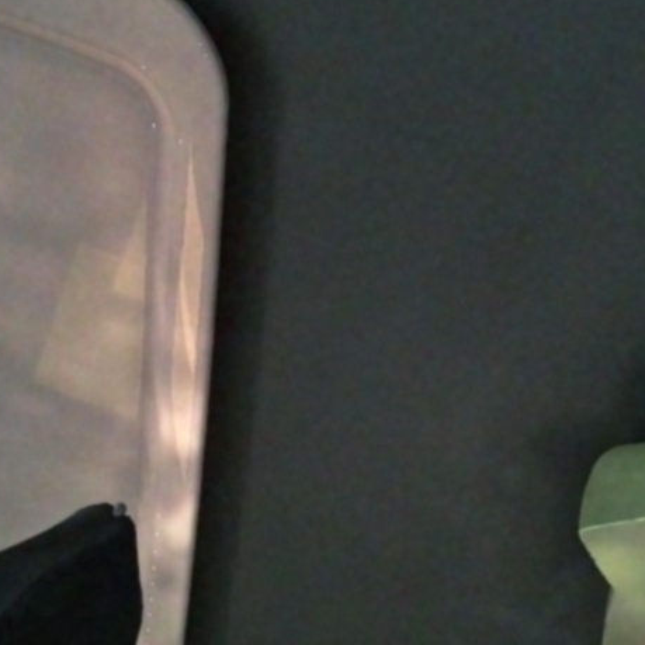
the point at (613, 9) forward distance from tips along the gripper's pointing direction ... 91 mm
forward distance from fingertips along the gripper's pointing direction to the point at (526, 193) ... 91 mm
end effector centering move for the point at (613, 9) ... 22 mm to the right, 29 mm up
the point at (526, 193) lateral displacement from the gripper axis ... 9 mm to the right
